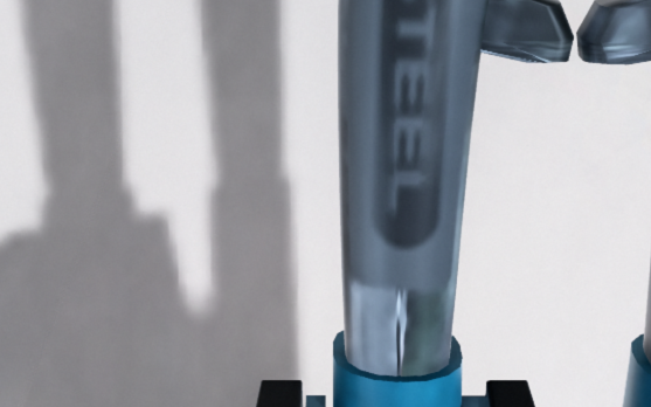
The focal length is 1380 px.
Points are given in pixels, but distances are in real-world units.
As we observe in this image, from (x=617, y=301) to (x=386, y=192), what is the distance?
0.137 metres

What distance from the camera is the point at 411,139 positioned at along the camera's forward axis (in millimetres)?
125

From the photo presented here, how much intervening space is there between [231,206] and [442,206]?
89mm

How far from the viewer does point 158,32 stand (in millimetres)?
203

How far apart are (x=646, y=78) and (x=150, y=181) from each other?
0.317ft

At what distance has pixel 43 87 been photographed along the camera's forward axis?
19.6 cm

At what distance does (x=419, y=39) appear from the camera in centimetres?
12.2

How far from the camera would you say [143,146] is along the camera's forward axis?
8.05 inches

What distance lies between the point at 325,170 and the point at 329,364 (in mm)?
32

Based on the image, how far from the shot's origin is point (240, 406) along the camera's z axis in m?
0.218

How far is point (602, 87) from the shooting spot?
245 mm

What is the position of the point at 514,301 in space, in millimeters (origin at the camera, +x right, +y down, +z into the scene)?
(33, 17, 242)

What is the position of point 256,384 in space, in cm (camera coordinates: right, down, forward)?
(-1.1, 2.9, 21.9)

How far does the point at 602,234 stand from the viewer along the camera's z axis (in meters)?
0.249

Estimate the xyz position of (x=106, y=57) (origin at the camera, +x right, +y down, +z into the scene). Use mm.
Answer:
(-31, -21, 200)

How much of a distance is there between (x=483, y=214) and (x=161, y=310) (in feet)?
0.197

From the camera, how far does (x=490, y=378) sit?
241mm
